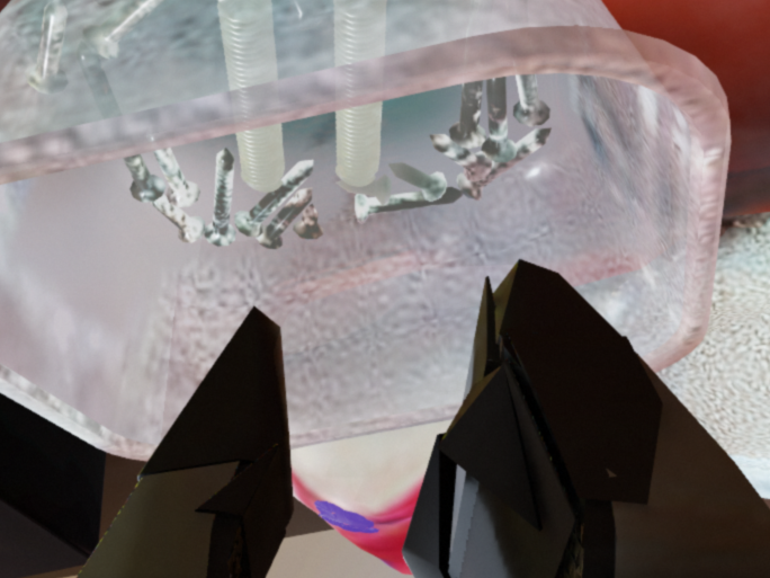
> What is the projected distance from the fingertips to the small screw at (277, 222) along the approach direction? Tell me briefly.
Approximately 63 millimetres.
> How far does the arm still need to advance before the fingertips are even with the spring at (350, 123)? Tell me briefly.
53 millimetres along the approach axis.
> the surface at (87, 541) or the surface at (175, 190) closer to fingers
Tell me briefly.
Looks like the surface at (175, 190).
> How much further along its pointing direction must the tool tip go to reach the level of the surface at (460, 183)? Tell me briefly.
65 millimetres.
